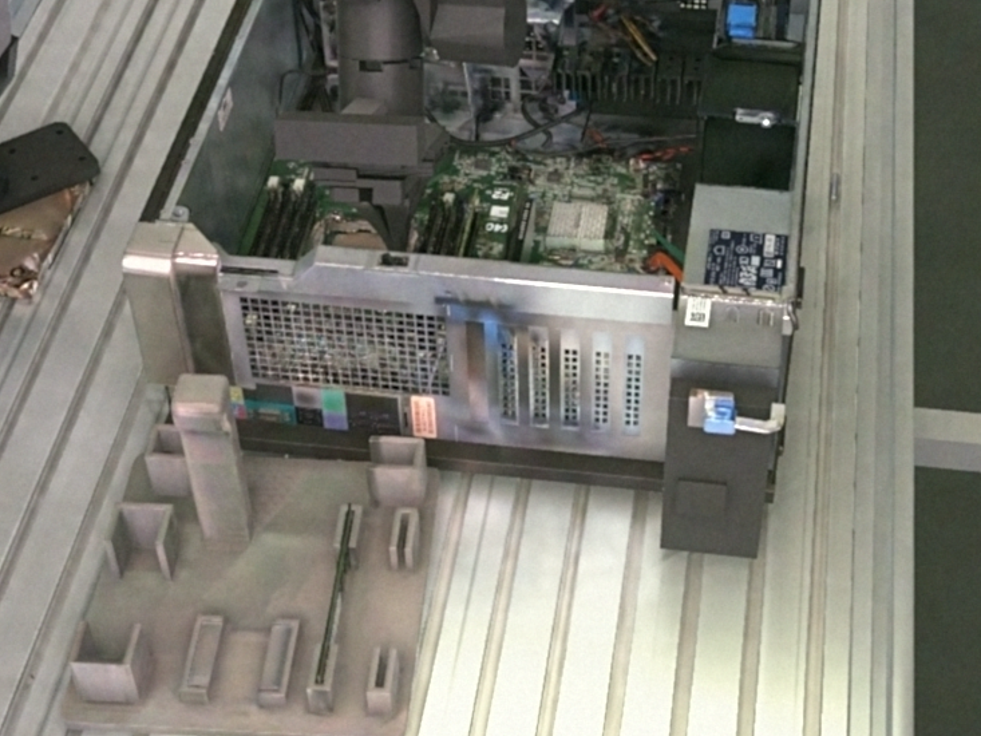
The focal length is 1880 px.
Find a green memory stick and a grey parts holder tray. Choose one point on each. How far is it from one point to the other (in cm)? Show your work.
Green memory stick: pixel (331, 626), depth ~ 114.9 cm
Grey parts holder tray: pixel (205, 543), depth ~ 122.1 cm
Difference in the image plane ~ 10.2 cm
Depth difference = 122.1 - 114.9 = 7.2 cm
Straight-line distance = sqrt(difference in the image plane**2 + depth difference**2) = sqrt(10.2**2 + 7.2**2) = 12.5 cm
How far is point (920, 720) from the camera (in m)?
2.116
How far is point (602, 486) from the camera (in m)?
1.261
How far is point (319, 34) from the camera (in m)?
1.563
